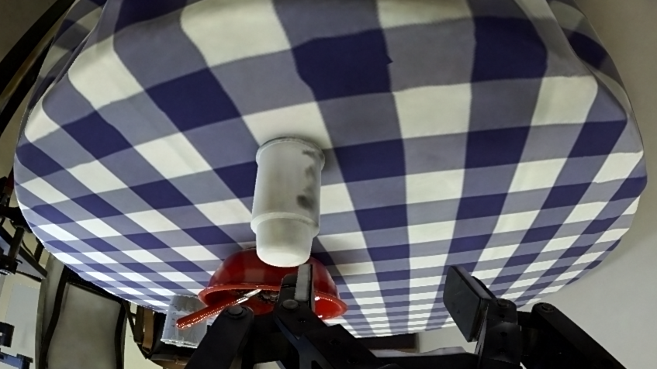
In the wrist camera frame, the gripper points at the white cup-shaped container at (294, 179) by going up.
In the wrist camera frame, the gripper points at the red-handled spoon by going down.
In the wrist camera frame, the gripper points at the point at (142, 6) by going up.
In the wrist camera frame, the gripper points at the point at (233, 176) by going up.
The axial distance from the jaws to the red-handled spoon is 0.170 metres.
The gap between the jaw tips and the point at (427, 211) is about 0.132 metres.
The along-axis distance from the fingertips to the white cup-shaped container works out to 0.033 metres.
